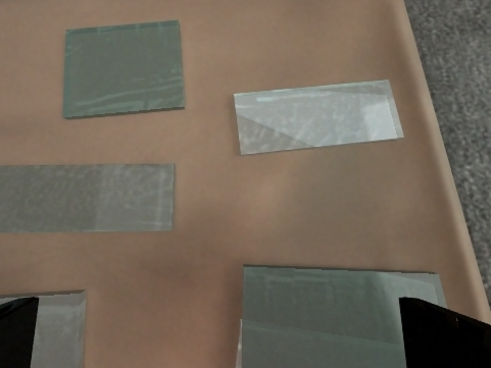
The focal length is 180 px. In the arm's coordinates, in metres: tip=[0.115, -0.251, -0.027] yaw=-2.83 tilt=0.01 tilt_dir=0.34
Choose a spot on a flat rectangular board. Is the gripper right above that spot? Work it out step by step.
Flat rectangular board: at (175, 331)
Where the gripper would land: (223, 287)
Gap right in the image ≈ -0.019 m
Gap up in the image ≈ -0.016 m
Image right, in the arm's axes = (cos(yaw), sin(yaw)) = (cos(-2.83), sin(-2.83)) = (-0.952, -0.307)
Image up, in the arm's axes = (-sin(yaw), cos(yaw)) = (0.307, -0.952)
Move = gap right · image right + gap up · image up = -0.019 · (-0.952, -0.307) + (-0.016) · (0.307, -0.952) = (0.013, 0.021) m
Goal = tip + move = (0.115, -0.251) + (0.013, 0.021) = (0.128, -0.230) m
Distance to move = √(0.013² + 0.021²) = 0.025 m
Lined up (within 0.02 m)? 0.025 ≥ 0.02, so no
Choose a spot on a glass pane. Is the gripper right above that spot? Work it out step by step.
Glass pane: at (119, 83)
Where the gripper would land: (223, 287)
Gap right in the image ≈ -0.048 m
Gap up in the image ≈ 0.087 m
Image right, in the arm's axes = (cos(yaw), sin(yaw)) = (cos(-2.83), sin(-2.83)) = (-0.952, -0.307)
Image up, in the arm's axes = (-sin(yaw), cos(yaw)) = (0.307, -0.952)
Move = gap right · image right + gap up · image up = -0.048 · (-0.952, -0.307) + 0.087 · (0.307, -0.952) = (0.072, -0.068) m
Goal = tip + move = (0.115, -0.251) + (0.072, -0.068) = (0.187, -0.319) m
Distance to move = √(0.072² + (-0.068)²) = 0.099 m
Lined up (within 0.02 m)? 0.099 ≥ 0.02, so no
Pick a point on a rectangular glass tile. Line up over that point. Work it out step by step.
Rectangular glass tile: at (39, 195)
Where the gripper would land: (223, 287)
Gap right in the image ≈ -0.076 m
Gap up in the image ≈ 0.037 m
Image right, in the arm's axes = (cos(yaw), sin(yaw)) = (cos(-2.83), sin(-2.83)) = (-0.952, -0.307)
Image up, in the arm's axes = (-sin(yaw), cos(yaw)) = (0.307, -0.952)
Move = gap right · image right + gap up · image up = -0.076 · (-0.952, -0.307) + 0.037 · (0.307, -0.952) = (0.084, -0.012) m
Goal = tip + move = (0.115, -0.251) + (0.084, -0.012) = (0.199, -0.263) m
Distance to move = √(0.084² + (-0.012)²) = 0.085 m
Lined up before moving (within 0.02 m)? 0.085 ≥ 0.02, so no
